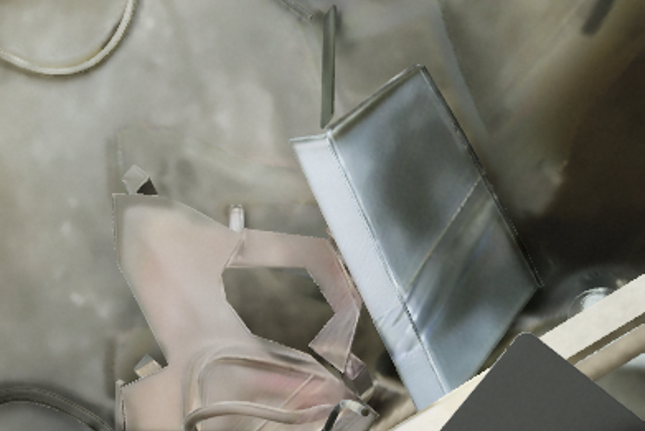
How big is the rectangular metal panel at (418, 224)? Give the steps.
True size ≈ 23.0 cm
Edge pixels: (358, 103), (486, 359)
Apparent size = √((486 - 358)² + (359 - 103)²) = 286 px
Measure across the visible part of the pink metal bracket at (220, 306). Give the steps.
True size ≈ 17.2 cm
Edge pixels: (140, 306), (362, 306)
Apparent size = 362 - 140 = 222 px
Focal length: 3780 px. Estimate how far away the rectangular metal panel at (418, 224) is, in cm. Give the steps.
Distance = focal length · true size / apparent size = 3780 · 23.0 / 286 = 304.0 cm
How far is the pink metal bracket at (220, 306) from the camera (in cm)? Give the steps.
Distance = focal length · true size / apparent size = 3780 · 17.2 / 222 = 292.9 cm
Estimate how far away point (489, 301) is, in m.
2.962
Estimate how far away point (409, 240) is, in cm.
290.4
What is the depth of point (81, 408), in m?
3.030
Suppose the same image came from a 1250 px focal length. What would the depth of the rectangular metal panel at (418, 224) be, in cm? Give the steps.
Distance = focal length · true size / apparent size = 1250 · 23.0 / 286 = 100.5 cm
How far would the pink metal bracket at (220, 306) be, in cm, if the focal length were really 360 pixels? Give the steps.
Distance = focal length · true size / apparent size = 360 · 17.2 / 222 = 27.9 cm
